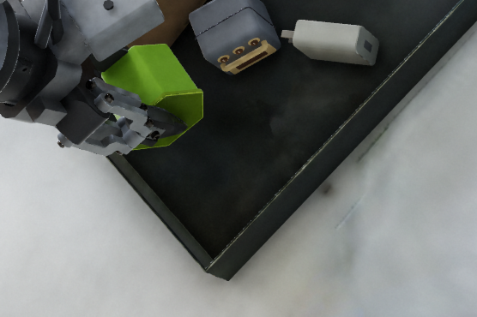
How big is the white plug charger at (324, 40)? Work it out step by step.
Actual size ≈ 6.3 cm
Edges: (281, 36), (378, 47)
Apparent size = √((378 - 281)² + (47 - 36)²) = 98 px
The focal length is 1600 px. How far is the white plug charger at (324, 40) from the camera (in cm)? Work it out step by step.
Distance = focal length · actual size / apparent size = 1600 · 6.3 / 98 = 102.9 cm
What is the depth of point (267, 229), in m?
1.027
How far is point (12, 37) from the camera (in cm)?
82.0
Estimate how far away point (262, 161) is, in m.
1.053
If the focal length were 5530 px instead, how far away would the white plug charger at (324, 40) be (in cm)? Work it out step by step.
Distance = focal length · actual size / apparent size = 5530 · 6.3 / 98 = 355.5 cm
